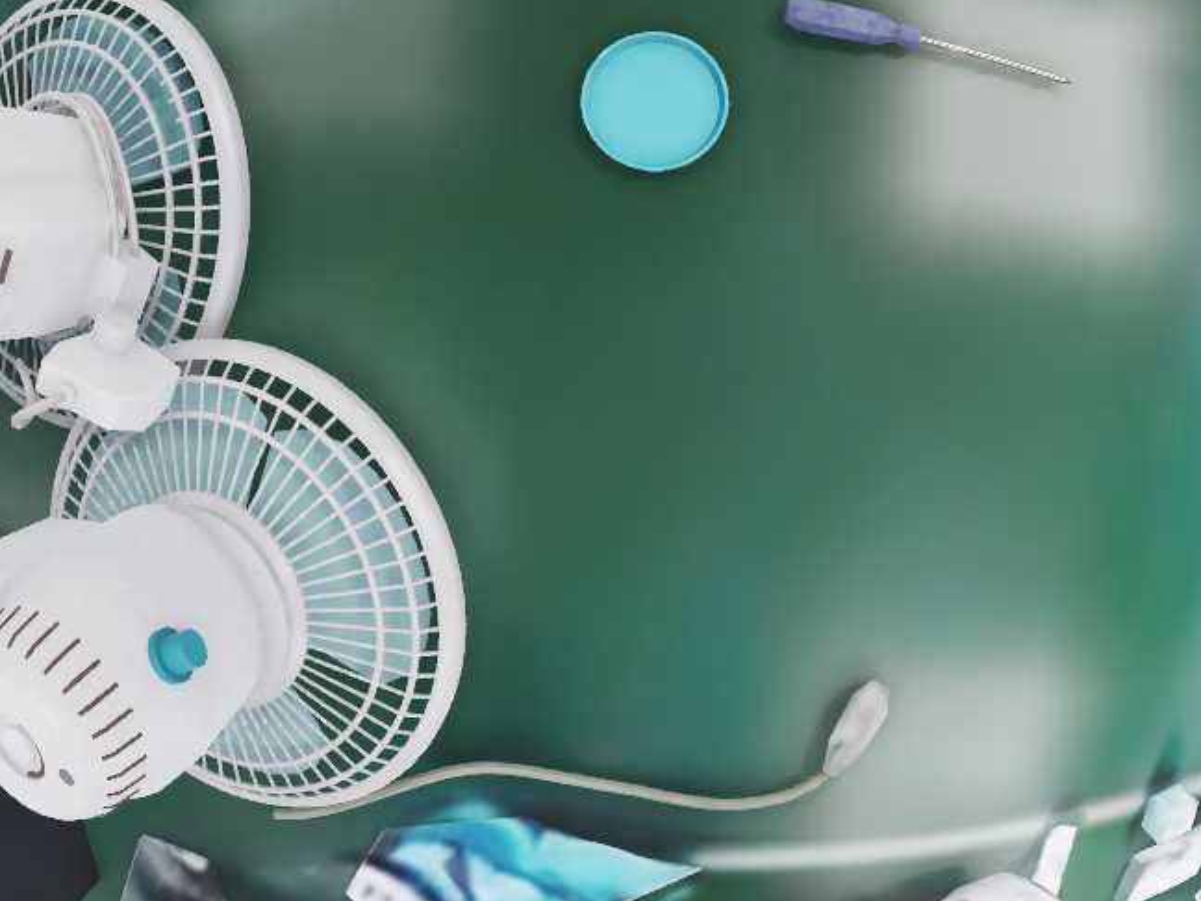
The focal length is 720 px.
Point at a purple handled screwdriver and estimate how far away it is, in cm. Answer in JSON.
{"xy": [834, 21], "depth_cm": 26.1}
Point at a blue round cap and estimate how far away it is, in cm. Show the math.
Location: (684, 102)
Endpoints: (581, 101), (728, 101)
Span in the image = 728 - 581 = 147 px
Real span ≈ 5.9 cm
Depth = focal length * real span / span in the image = 720 * 5.9 / 147 = 28.9 cm
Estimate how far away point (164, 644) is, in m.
0.177
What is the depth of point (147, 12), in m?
0.229
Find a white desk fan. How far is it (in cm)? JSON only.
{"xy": [41, 269], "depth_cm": 18.3}
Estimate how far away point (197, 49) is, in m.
0.240
